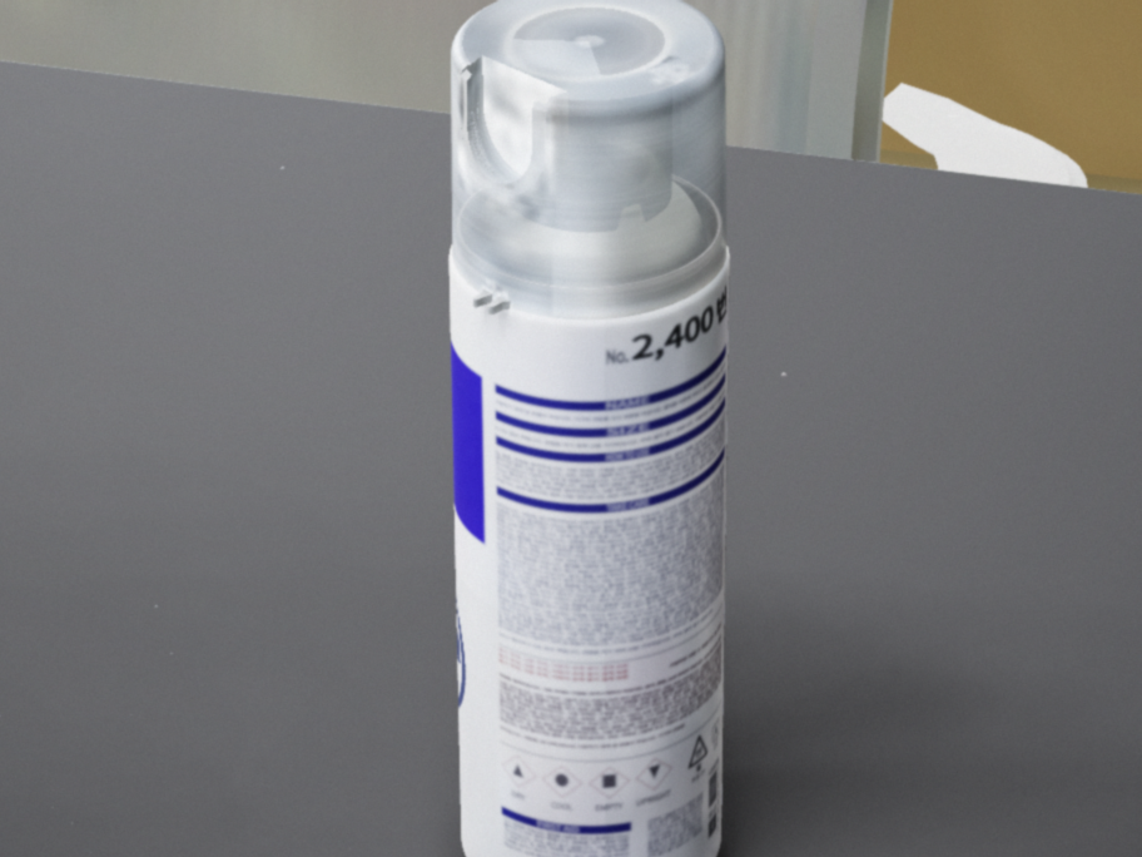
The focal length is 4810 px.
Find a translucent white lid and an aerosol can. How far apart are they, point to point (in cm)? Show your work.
Translucent white lid: at (577, 232), depth ≈ 100.0 cm
Aerosol can: at (592, 434), depth ≈ 102.5 cm
Difference in the image plane ≈ 4.2 cm
Depth difference = 102.5 - 100.0 = 2.5 cm
Total distance = √(difference in the image plane² + depth difference²) = √(4.2² + 2.5²) = 4.9 cm
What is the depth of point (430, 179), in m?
1.402
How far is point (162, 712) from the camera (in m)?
1.172
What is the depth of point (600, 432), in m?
1.025
